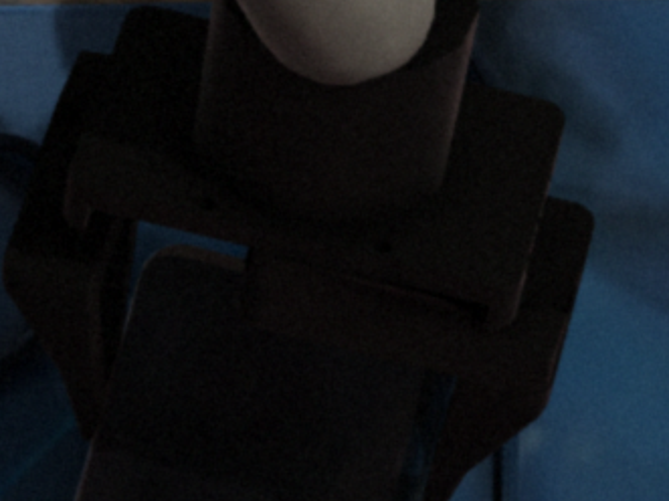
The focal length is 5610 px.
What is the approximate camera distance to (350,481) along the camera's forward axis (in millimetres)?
1300

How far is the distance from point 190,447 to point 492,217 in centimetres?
11.0

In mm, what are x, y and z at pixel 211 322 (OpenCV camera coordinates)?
(-29, 17, 1314)

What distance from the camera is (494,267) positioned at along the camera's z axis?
48.05 inches

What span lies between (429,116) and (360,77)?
2.6 cm

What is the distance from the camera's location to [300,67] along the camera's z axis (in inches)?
46.88

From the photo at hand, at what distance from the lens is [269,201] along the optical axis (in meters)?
1.220

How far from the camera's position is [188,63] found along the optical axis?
1256 mm

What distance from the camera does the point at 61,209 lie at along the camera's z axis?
1.254m

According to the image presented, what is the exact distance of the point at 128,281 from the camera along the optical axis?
1.304 metres

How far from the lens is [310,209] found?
121.8cm

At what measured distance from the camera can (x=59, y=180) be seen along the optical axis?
125.5 centimetres

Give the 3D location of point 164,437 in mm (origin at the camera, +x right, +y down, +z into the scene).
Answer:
(-39, 43, 1301)

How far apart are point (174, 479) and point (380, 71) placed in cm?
14.7

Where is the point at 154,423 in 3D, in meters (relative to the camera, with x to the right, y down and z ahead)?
(-0.042, 0.040, 1.303)
